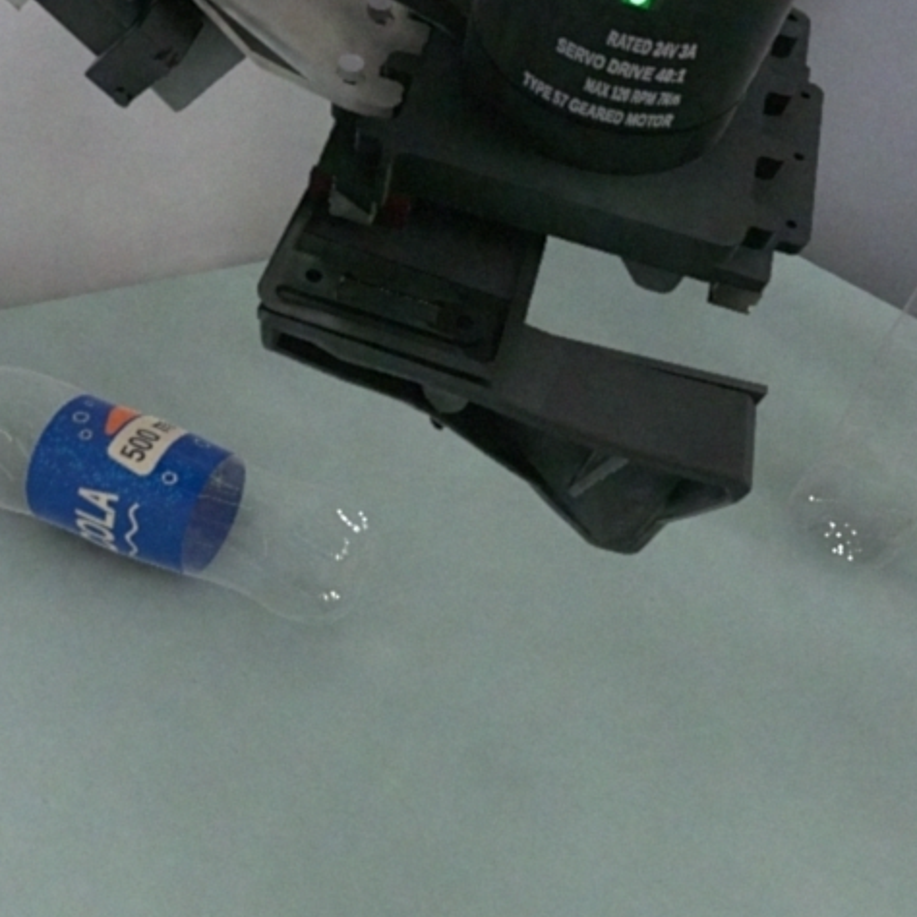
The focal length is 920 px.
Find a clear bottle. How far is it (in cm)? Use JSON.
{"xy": [111, 480], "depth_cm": 37.1}
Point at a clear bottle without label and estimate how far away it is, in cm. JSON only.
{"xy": [840, 494], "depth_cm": 46.1}
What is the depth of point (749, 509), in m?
0.503
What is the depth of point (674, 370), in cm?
18.6
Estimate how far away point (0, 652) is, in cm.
36.0
